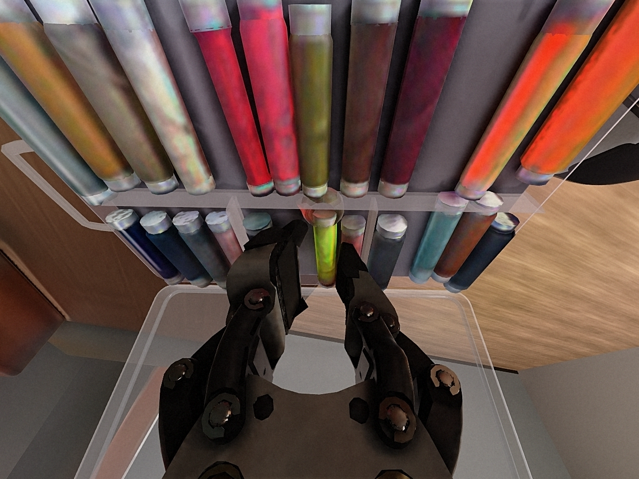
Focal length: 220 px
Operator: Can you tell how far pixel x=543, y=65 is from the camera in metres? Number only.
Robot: 0.06
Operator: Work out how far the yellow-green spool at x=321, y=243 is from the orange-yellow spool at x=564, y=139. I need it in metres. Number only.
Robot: 0.10
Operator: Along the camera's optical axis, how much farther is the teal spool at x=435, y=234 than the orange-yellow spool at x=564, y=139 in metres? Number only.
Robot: 0.04
